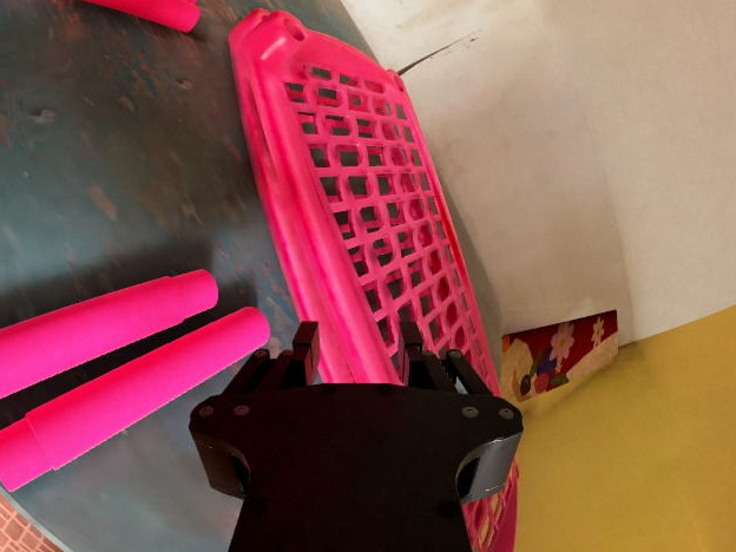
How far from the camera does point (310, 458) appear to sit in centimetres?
7.1

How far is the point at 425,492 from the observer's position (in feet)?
0.20

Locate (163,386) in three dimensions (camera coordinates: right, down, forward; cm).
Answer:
(-9.3, 5.0, 13.8)

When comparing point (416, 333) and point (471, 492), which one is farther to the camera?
point (416, 333)

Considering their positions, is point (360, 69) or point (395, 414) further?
point (360, 69)

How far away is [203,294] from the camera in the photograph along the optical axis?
0.573ft

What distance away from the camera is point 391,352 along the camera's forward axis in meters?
0.27

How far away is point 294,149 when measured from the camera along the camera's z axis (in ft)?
0.79

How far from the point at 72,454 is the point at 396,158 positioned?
44.1 centimetres

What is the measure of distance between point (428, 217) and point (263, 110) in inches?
8.48

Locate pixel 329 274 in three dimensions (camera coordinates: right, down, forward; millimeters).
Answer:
(-25, -1, 235)

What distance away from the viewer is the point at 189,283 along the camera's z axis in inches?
6.65

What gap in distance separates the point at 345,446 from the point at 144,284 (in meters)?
0.13

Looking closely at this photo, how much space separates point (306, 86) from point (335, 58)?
0.06m

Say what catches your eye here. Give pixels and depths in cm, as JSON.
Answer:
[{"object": "pink grid shelf", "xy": [367, 356], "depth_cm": 24.2}, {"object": "pink tube leg", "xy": [81, 328], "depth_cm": 11.3}]

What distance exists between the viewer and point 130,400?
122mm

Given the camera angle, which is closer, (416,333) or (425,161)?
(416,333)

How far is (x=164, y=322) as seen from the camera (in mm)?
153
